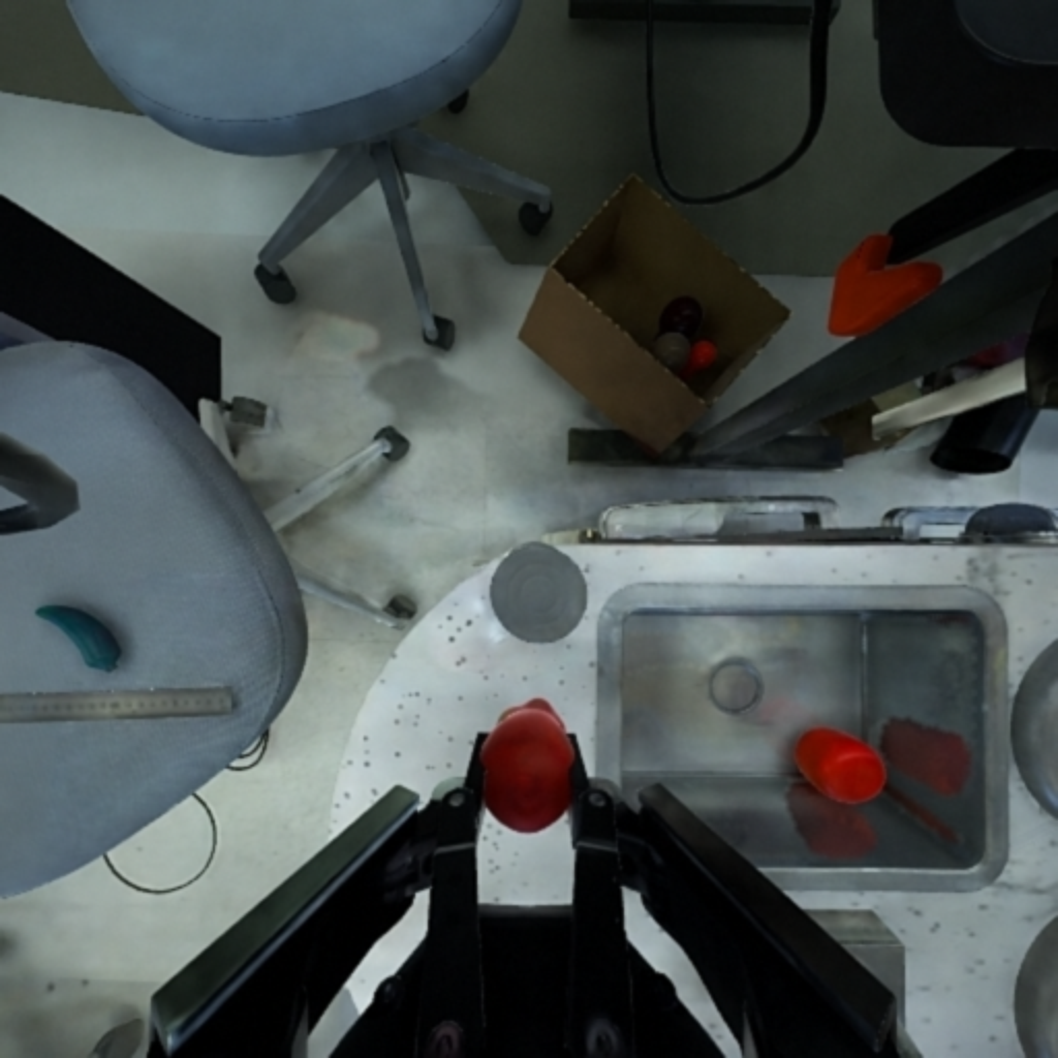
Jaw opening for the red toy seen at (540,757)?
3.3 cm
Identify the one closer to the camera: the red toy seen at (540,757) or the teal toy seen at (100,645).
the red toy
Can you tell whether the grey cylinder is broader than 8 cm? Write 1 for yes and 0 for no.
0
Guess how far the grey cylinder is from the lens.
14.6 cm
